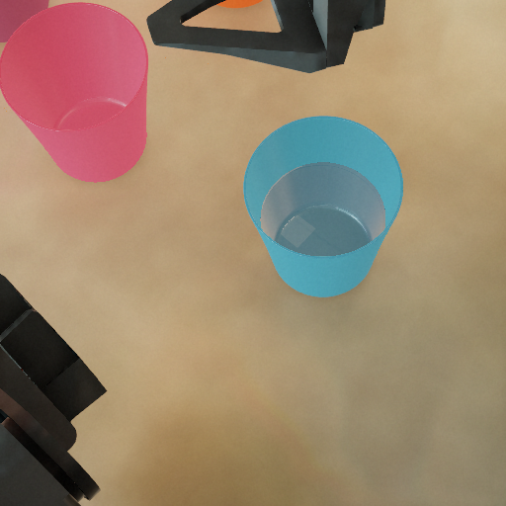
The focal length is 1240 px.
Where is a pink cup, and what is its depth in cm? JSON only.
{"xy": [57, 66], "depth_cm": 69.8}
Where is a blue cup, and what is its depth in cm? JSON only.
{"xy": [333, 173], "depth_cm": 65.7}
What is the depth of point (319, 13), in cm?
55.3
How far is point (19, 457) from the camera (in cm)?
36.5
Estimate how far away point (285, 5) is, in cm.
57.2
